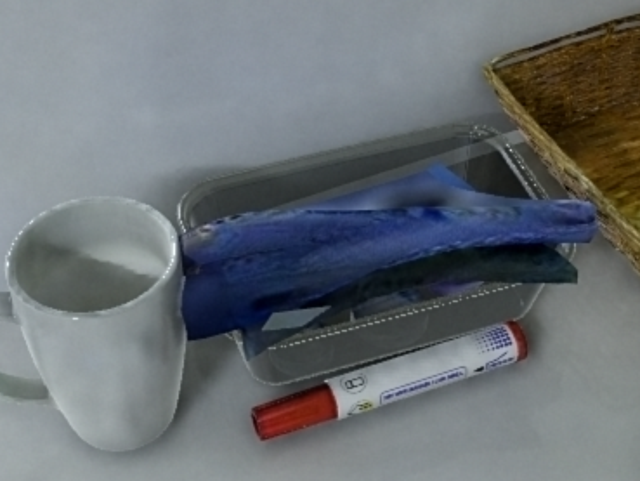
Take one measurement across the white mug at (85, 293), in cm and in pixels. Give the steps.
Real size ≈ 10.0 cm
Edges: (35, 404), (130, 199)
Size in the image = √((130 - 35)² + (404 - 199)²) = 226 px
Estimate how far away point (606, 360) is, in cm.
58.1
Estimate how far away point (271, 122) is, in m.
0.607
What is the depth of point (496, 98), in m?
0.673
